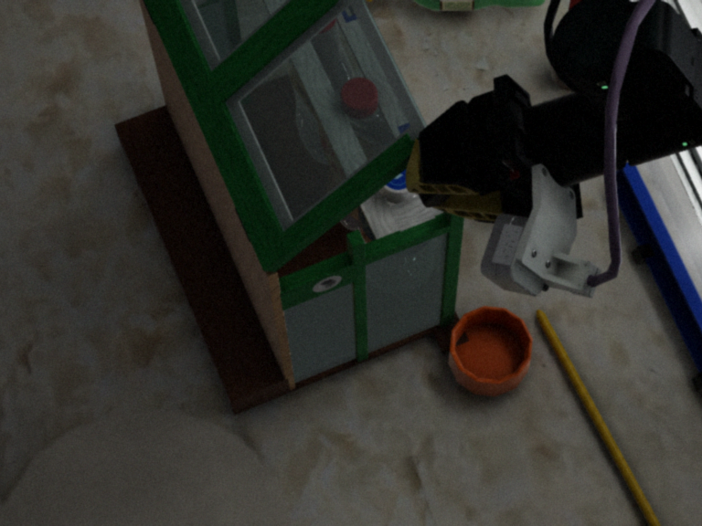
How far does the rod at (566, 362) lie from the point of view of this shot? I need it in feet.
Roughly 5 feet from the viewpoint.

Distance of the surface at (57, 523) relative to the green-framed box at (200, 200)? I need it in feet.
It comes to 1 foot.

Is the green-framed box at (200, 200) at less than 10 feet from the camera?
Yes.

